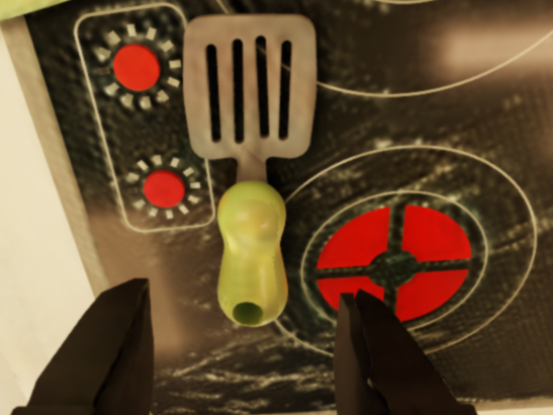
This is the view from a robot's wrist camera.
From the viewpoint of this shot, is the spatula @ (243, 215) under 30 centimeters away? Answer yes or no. yes
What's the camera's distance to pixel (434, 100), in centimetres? 14.0 centimeters
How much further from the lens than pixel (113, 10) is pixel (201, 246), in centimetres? 4.1 centimeters
